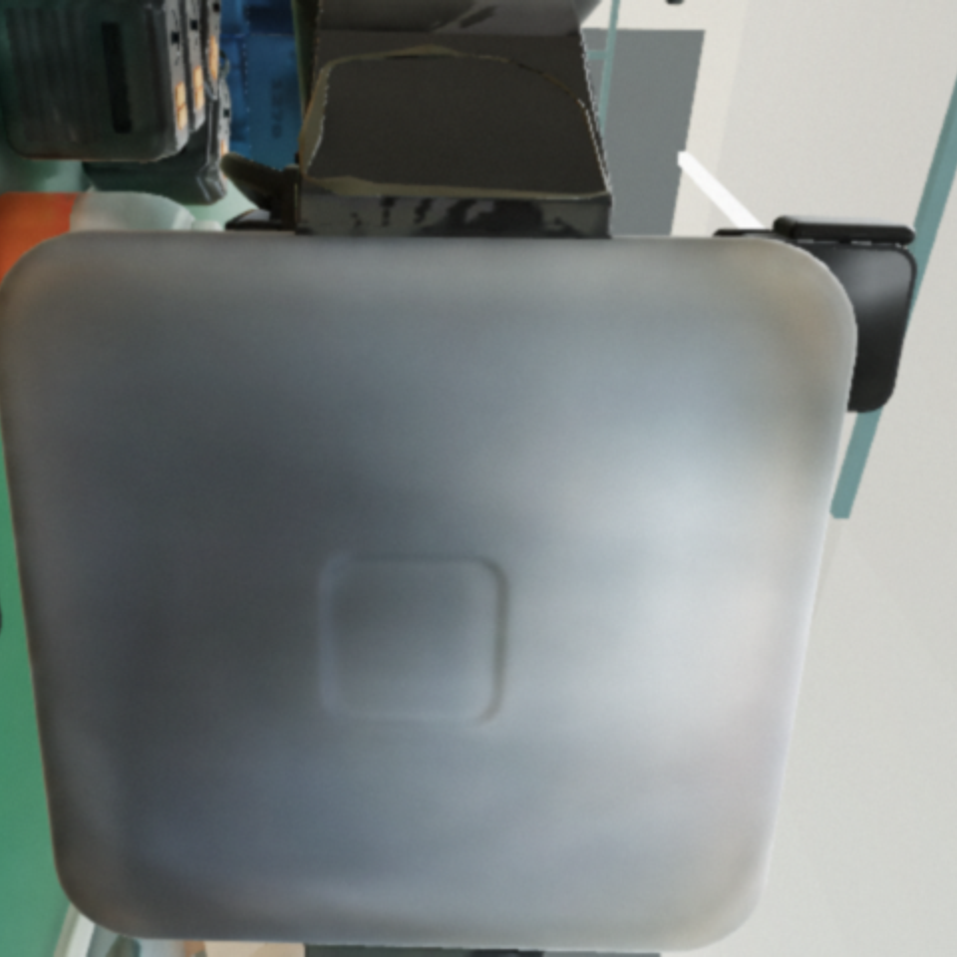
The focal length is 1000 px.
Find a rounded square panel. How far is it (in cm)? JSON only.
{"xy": [276, 686], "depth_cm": 9.5}
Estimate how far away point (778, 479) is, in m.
0.087
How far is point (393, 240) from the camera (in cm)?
8.2
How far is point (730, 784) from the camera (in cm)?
9.8
